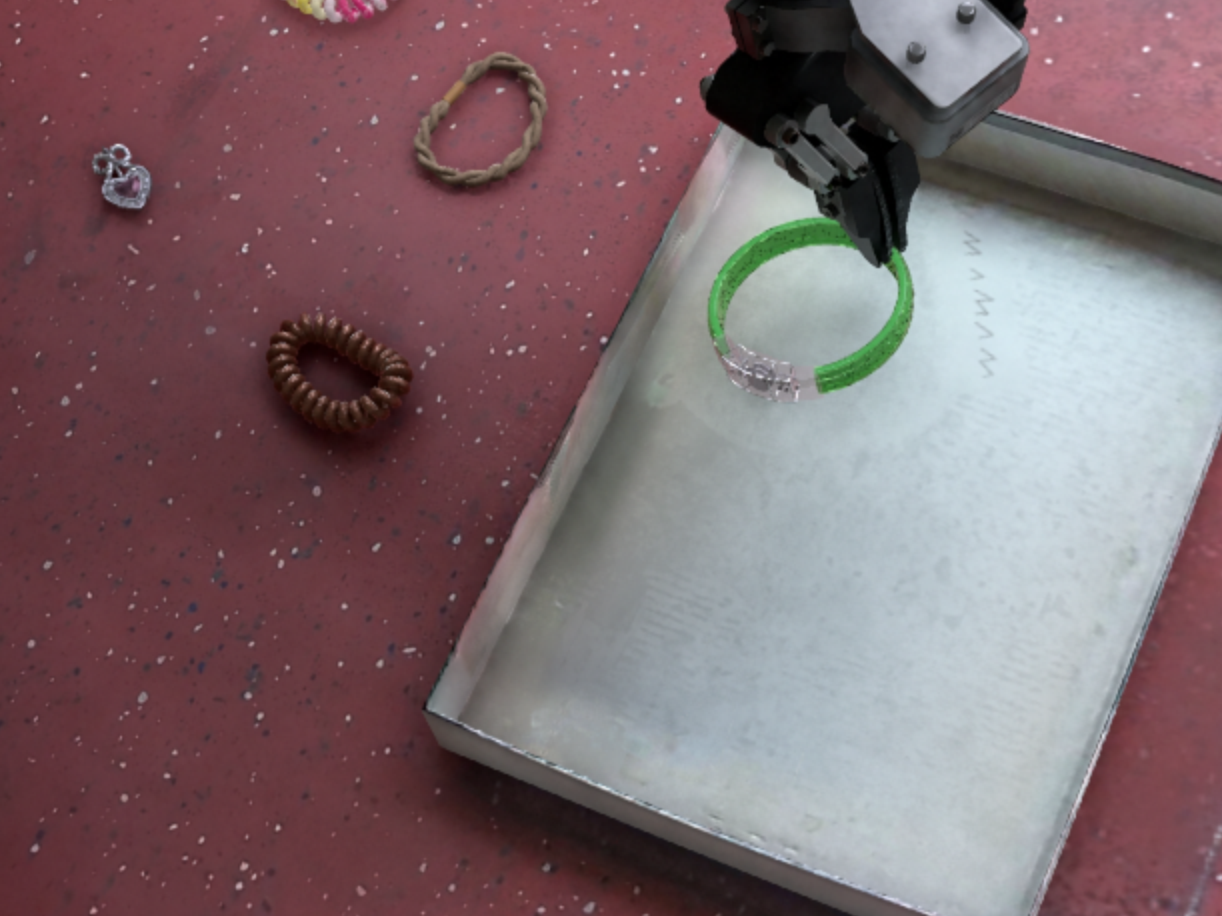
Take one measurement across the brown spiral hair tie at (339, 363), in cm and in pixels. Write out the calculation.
Actual size ≈ 4.0 cm
Edge pixels: (306, 419), (358, 332)
Size in the image = sqrt((358 - 306)^2 + (419 - 332)^2) = 101 px
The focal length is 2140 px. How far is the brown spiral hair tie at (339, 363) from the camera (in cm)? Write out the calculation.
Distance = focal length * actual size / size in the image = 2140 * 4.0 / 101 = 84.8 cm
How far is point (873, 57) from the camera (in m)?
0.64
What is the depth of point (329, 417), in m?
0.80
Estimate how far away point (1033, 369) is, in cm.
78.3
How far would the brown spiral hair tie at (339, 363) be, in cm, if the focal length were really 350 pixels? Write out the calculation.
Distance = focal length * actual size / size in the image = 350 * 4.0 / 101 = 13.9 cm
